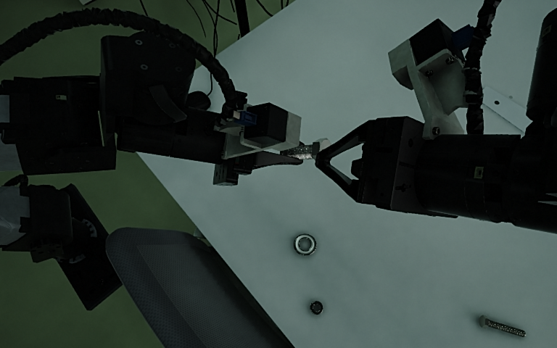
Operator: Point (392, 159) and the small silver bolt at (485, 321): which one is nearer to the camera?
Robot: Measured from the camera, the closer of point (392, 159) and the small silver bolt at (485, 321) is point (392, 159).
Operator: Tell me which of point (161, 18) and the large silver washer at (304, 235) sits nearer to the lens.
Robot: Of the two, point (161, 18) and the large silver washer at (304, 235), the one nearest the camera is the large silver washer at (304, 235).
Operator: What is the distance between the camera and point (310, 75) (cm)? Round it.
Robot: Point (310, 75) is at a depth of 70 cm.
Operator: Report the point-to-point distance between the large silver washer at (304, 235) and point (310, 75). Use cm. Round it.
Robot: Measured point to point, the large silver washer at (304, 235) and point (310, 75) are 34 cm apart.
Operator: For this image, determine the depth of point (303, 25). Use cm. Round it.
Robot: The distance between the camera and point (303, 25) comes out to 75 cm.
